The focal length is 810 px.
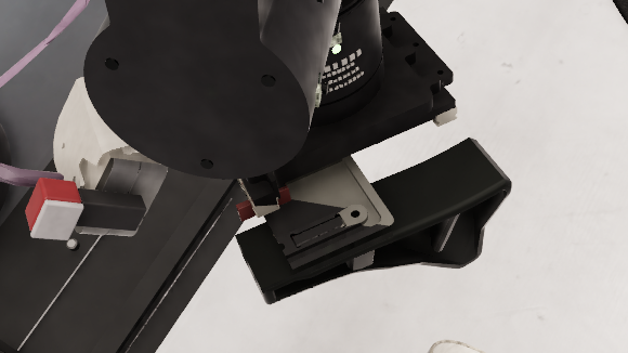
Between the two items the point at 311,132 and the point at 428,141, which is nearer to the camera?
the point at 311,132

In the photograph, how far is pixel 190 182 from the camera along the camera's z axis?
62.0 cm

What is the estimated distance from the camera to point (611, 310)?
1.884 feet

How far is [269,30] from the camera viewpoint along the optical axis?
0.181 m

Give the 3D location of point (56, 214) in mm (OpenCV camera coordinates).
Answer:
(-89, 13, 279)

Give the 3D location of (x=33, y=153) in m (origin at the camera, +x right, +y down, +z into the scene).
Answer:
(-0.222, -0.018, 0.636)

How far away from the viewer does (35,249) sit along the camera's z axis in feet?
1.982

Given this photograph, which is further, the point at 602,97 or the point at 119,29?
the point at 602,97

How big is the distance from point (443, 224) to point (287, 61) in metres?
0.157

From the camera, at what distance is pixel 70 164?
31.0 centimetres

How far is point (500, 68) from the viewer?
0.642 m

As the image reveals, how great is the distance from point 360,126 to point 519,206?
0.337 m

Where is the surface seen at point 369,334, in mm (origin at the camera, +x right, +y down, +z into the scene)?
(40, 112, 576)

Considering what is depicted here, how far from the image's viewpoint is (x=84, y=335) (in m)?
0.584

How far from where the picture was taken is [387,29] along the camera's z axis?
0.333m

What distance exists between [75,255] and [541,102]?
376 millimetres

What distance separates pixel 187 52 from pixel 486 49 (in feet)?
1.639

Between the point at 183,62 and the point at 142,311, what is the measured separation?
43.0 centimetres

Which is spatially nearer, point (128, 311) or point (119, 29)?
point (119, 29)

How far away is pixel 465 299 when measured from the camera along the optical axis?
58.2cm

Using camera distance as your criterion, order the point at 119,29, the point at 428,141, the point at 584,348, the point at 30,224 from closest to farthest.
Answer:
the point at 119,29, the point at 30,224, the point at 584,348, the point at 428,141

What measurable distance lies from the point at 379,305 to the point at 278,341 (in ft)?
0.252

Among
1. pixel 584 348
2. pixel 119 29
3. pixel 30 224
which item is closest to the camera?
pixel 119 29
